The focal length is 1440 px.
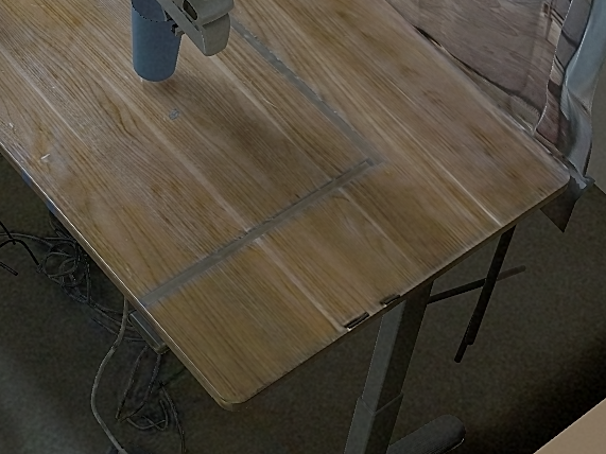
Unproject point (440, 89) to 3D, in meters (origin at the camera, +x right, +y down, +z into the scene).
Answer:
(0.241, -0.240, 2.508)

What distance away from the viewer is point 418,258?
229.1cm

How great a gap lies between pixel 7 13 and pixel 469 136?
2.698 ft

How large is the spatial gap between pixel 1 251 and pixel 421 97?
3.963ft

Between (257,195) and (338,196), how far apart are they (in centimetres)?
13.2

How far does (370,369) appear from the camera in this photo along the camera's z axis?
258.9cm

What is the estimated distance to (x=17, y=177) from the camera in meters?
3.40

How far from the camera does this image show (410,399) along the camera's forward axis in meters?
3.14

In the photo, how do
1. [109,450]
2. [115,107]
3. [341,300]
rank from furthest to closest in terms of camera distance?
[109,450], [115,107], [341,300]

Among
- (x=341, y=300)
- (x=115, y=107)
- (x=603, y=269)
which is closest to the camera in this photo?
(x=341, y=300)

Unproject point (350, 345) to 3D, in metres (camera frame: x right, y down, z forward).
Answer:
(0.107, 0.264, 3.208)

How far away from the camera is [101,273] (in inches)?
128.36

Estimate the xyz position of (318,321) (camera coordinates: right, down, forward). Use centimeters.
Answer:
(2.4, 14.6, 220.4)

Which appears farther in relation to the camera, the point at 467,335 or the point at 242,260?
the point at 467,335

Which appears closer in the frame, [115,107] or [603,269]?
[115,107]

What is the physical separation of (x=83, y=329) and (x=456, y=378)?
829mm

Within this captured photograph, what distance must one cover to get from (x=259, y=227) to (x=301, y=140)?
0.20 m

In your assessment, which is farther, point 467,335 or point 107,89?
point 467,335

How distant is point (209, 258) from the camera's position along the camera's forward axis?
2.25 metres

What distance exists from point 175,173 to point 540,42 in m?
0.64

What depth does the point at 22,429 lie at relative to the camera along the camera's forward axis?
3017 mm

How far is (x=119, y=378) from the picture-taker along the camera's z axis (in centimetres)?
310.7

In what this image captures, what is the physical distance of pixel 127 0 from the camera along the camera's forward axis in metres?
2.56
